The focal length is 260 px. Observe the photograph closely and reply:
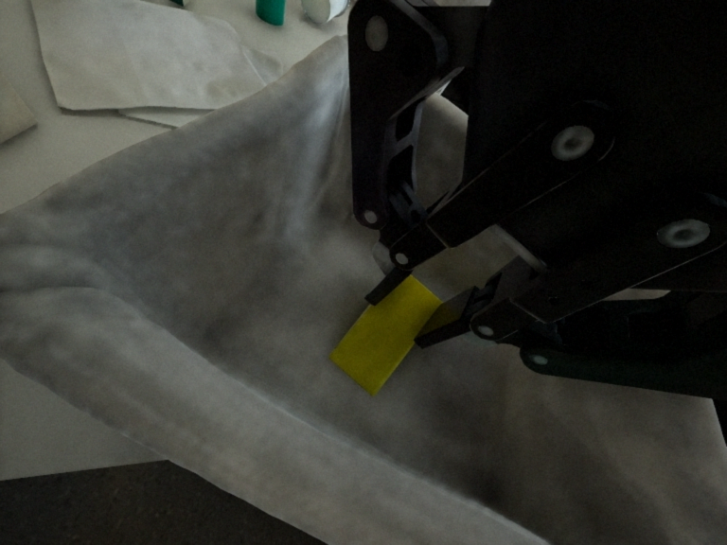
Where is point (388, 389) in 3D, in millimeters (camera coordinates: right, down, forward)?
(13, 58, 128)

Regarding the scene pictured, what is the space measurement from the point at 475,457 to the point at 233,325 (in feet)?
0.44

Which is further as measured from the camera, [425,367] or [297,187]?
[425,367]

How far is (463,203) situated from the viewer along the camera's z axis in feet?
0.21

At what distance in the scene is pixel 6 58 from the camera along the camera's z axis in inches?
5.71

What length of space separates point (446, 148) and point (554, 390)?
0.12m

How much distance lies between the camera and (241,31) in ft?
0.80

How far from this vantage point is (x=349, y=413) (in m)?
0.12

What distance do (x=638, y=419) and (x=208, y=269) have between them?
0.16m

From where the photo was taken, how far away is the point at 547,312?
0.07 metres

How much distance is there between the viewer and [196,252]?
7.3 centimetres

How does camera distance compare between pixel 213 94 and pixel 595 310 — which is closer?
pixel 595 310

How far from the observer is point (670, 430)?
0.09 meters

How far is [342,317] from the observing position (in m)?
0.14

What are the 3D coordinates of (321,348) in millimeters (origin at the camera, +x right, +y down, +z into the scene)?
(-21, 37, 125)

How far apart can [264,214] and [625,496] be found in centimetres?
15.7

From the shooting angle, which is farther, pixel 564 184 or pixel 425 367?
pixel 425 367

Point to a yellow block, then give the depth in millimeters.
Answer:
(373, 360), 126 millimeters
